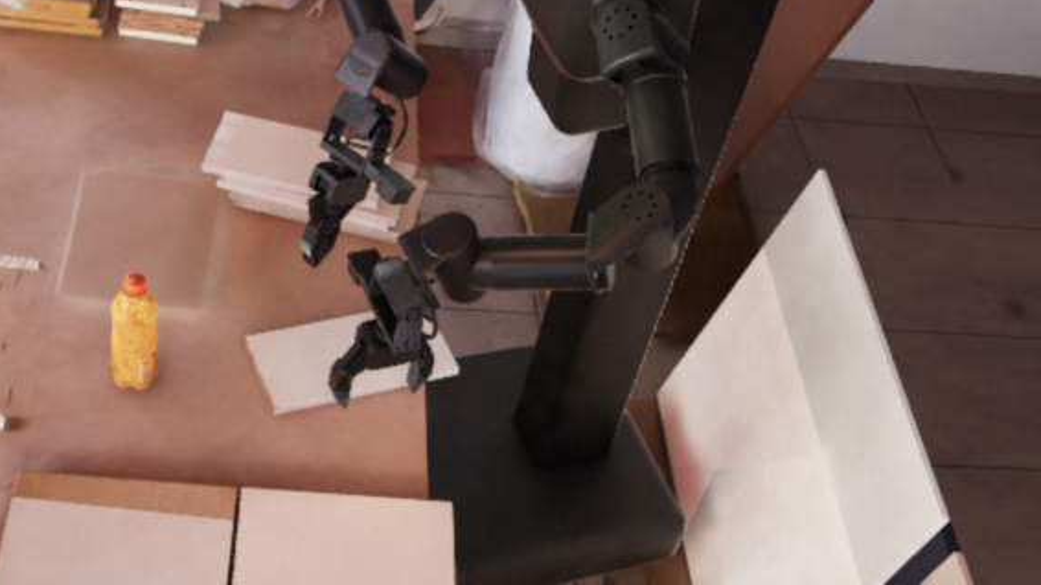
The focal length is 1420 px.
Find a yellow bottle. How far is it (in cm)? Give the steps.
Location: (140, 339)
Edges: (112, 338), (157, 338)
Span in pixels = 157 - 112 = 45 px
Physical span ≈ 6.2 cm
Depth = focal length × physical span / span in pixels = 1420 × 6.2 / 45 = 195.6 cm
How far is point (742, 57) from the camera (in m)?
2.342
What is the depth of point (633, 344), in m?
2.825
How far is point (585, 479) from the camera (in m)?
3.041
